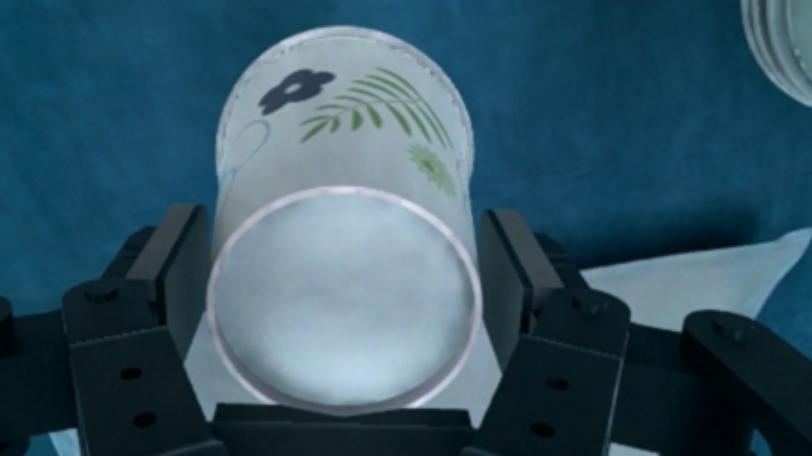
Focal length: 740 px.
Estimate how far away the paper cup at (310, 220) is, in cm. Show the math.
Real size: about 4.9 cm
Edges: (214, 220), (472, 220)
Size in the image = 472 - 214 = 258 px
Depth = focal length * real size / size in the image = 740 * 4.9 / 258 = 14.1 cm
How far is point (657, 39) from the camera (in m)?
0.303
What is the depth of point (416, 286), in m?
0.135
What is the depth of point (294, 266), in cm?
13.4
